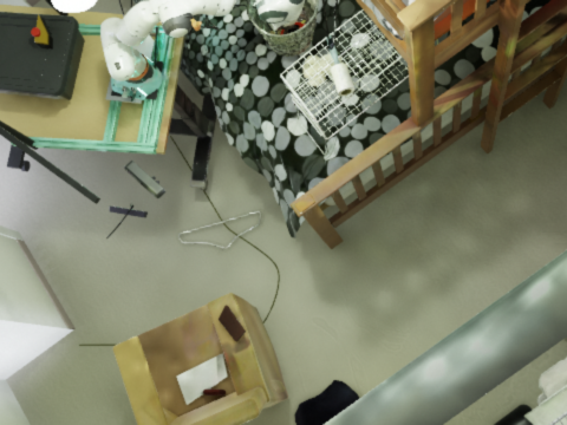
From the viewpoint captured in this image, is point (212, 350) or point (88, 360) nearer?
point (212, 350)

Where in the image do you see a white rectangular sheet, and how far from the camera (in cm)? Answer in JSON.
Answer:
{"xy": [208, 370], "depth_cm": 351.1}

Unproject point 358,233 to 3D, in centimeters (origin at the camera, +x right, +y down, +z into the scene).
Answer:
(36.9, 10.2, 396.9)

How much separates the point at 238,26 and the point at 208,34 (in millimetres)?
142

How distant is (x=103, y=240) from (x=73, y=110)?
3.048 ft

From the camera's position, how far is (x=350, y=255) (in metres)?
3.955

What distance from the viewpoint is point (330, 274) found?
3.954 metres

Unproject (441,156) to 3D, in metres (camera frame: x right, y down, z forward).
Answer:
(0.773, -0.275, 3.969)

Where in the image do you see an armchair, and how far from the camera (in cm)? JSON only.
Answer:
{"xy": [189, 338], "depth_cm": 356.6}

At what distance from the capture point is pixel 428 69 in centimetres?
256.5

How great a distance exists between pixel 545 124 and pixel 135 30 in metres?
2.071

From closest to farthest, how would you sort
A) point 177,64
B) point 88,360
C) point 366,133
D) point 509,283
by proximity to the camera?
point 366,133, point 177,64, point 509,283, point 88,360

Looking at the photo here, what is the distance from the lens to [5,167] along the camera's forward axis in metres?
4.410

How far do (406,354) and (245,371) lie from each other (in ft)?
2.951

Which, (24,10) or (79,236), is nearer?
(24,10)

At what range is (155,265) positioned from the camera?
4.133m

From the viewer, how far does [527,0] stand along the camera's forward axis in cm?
239.3

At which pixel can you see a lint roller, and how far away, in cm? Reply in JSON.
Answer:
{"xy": [346, 83], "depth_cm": 286.9}

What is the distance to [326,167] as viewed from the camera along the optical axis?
3221 mm

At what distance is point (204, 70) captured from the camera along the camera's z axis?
3.546m
